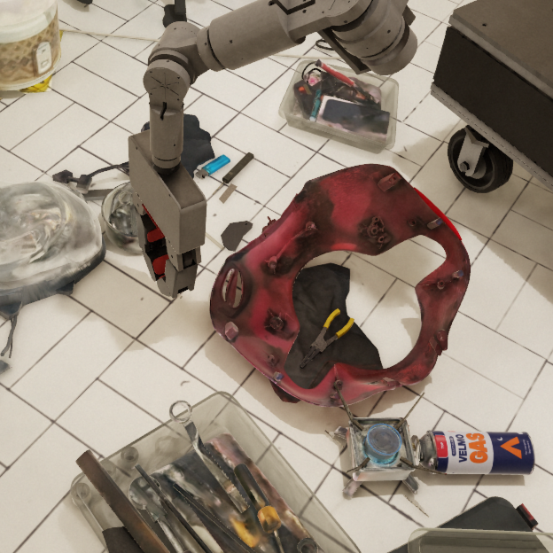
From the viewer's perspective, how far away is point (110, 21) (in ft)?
6.888

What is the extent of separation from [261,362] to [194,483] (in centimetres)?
23.3

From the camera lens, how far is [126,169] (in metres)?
1.758

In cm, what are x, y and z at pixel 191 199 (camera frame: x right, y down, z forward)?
(-12.3, -11.1, 128.7)

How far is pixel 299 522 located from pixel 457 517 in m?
0.228

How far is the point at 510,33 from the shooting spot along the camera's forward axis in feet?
4.943

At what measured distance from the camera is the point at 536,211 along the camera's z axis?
5.974ft

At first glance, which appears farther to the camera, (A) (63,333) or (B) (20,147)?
(B) (20,147)

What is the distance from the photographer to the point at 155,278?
153.2 centimetres

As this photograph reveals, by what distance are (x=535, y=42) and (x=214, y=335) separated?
29.07 inches

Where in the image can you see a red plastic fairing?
[364, 222]

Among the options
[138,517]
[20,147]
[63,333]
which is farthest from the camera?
[20,147]

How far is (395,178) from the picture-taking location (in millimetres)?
1509

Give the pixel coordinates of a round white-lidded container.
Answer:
[5, 44]

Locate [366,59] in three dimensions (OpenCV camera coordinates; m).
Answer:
(0.116, -0.279, 1.140)

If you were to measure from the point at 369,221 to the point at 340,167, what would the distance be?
293 millimetres

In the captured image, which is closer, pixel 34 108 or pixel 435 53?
pixel 34 108

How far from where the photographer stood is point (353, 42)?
3.612 feet

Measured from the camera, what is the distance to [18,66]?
1.828m
